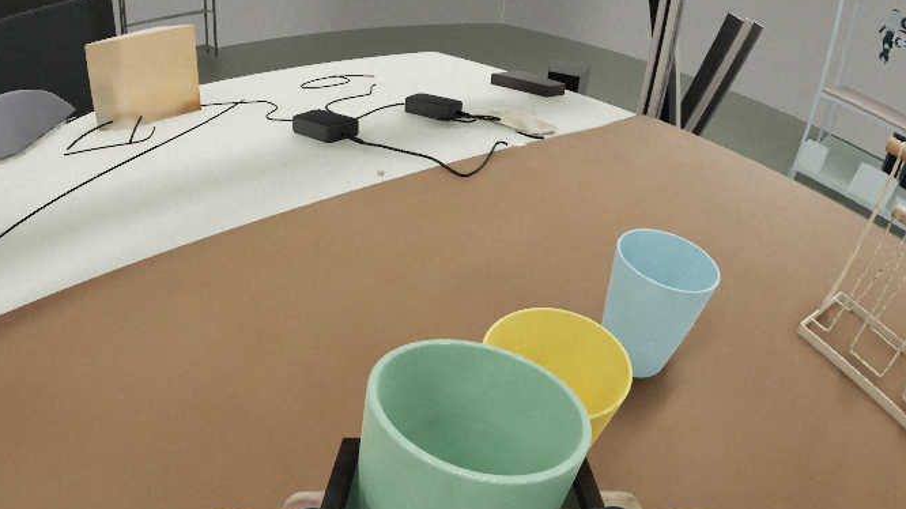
What translation of the gripper, in its own frame, lands the fingertips on the white wire cup rack located at <897, 149> (meters)? Digits only. Count left and down and forward as positive.
Answer:
[-0.387, -0.124, 0.166]
Could you work out how far sideways the hand must move to line up with the light blue cup located at <653, 312> (meters)? Digits only. Positive means left.
Answer:
-0.122
I want to know how far the light blue cup located at <653, 312> is from the camera. Answer in meters. Digits only.
Answer:
0.279
